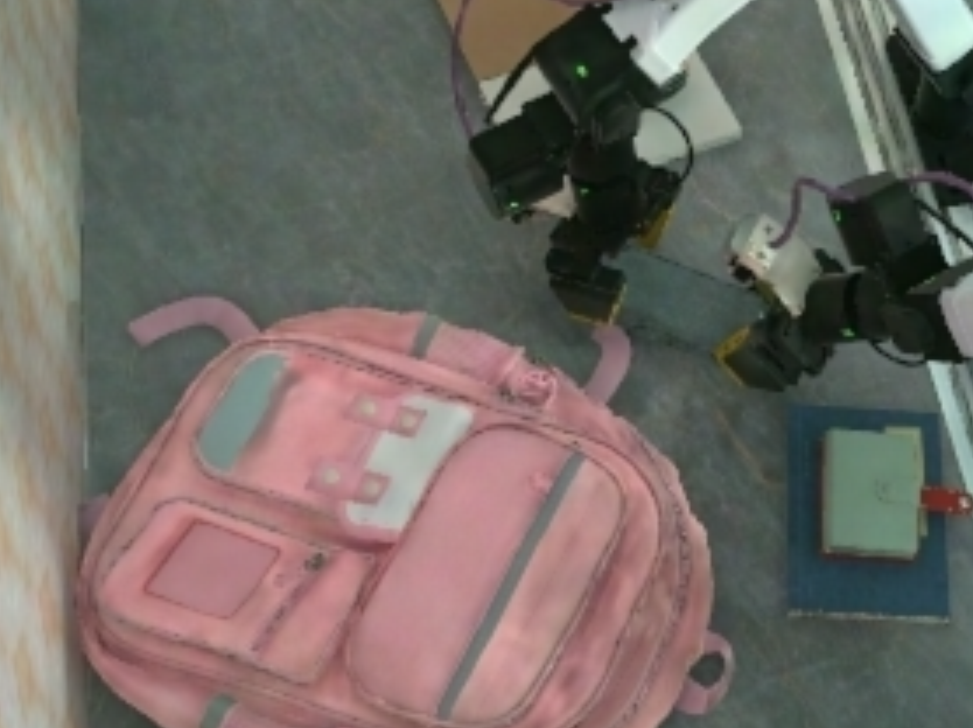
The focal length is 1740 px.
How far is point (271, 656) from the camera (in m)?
1.235
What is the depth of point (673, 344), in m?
1.483
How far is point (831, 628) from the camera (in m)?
1.366
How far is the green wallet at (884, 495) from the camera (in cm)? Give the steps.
Actual span ≈ 7.8 cm
Endpoints: (823, 495), (920, 495)
Apparent span = 920 − 823 = 97 px
Depth = focal length × actual span / apparent span = 1740 × 7.8 / 97 = 139.9 cm
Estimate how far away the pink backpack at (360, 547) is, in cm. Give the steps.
Actual span ≈ 45.3 cm
Endpoints: (80, 615), (678, 472)
Apparent span = √((678 − 80)² + (615 − 472)²) = 615 px
Depth = focal length × actual span / apparent span = 1740 × 45.3 / 615 = 128.2 cm
